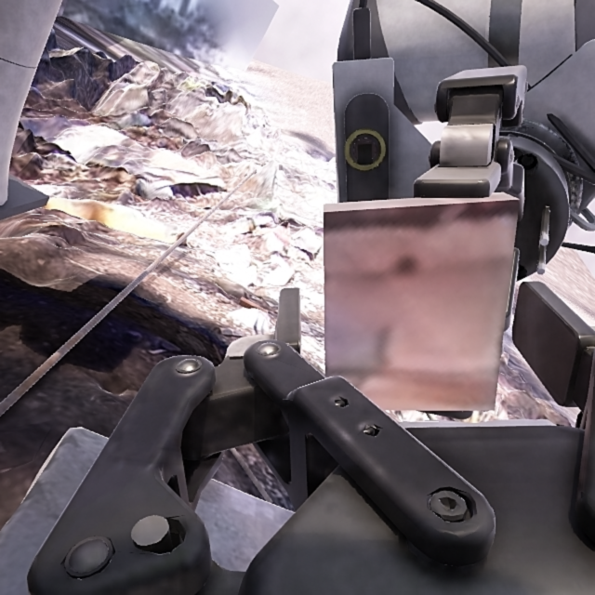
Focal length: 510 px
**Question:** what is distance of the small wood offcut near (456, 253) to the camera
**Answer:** 5.7 inches

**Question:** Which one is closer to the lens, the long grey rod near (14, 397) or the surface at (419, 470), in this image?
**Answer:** The surface at (419, 470)

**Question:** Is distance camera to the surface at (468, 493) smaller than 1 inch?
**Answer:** No

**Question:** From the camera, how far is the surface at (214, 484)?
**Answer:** 12.4 inches

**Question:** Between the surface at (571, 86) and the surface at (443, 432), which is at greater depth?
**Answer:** The surface at (571, 86)

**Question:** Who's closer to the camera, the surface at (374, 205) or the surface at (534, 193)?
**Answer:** The surface at (374, 205)

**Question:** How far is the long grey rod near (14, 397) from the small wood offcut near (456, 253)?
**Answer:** 17.1 inches

